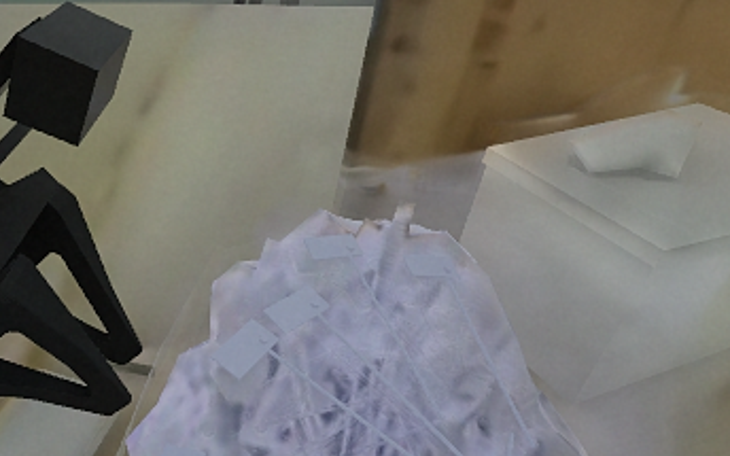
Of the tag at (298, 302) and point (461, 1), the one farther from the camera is point (461, 1).
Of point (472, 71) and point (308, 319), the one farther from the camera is point (472, 71).
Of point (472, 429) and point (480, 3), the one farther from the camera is point (480, 3).
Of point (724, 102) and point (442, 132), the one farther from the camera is point (724, 102).
